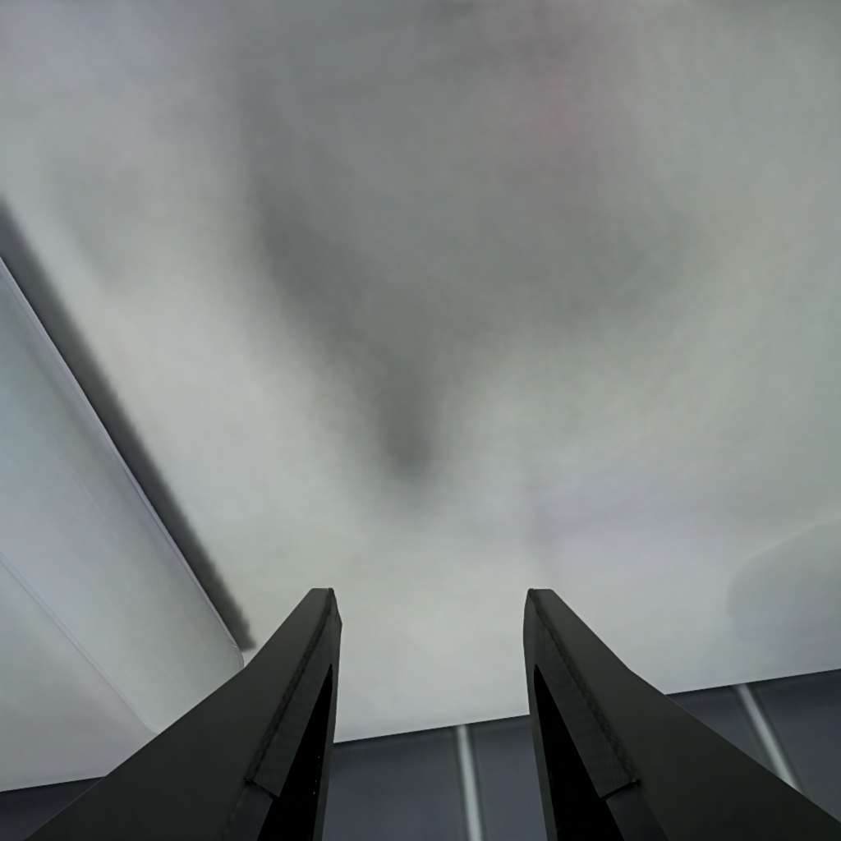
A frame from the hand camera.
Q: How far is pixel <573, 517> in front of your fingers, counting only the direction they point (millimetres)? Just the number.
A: 126
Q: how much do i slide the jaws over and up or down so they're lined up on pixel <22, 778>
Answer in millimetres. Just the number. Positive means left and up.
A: +233, -268
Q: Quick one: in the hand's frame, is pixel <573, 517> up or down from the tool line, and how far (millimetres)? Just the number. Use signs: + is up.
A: -66
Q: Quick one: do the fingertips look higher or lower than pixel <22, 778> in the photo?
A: higher
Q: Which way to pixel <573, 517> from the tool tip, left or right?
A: right
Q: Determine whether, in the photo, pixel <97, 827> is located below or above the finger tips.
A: below
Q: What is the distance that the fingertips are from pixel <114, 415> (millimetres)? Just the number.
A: 152
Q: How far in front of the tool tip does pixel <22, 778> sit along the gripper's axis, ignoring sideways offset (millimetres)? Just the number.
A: 149
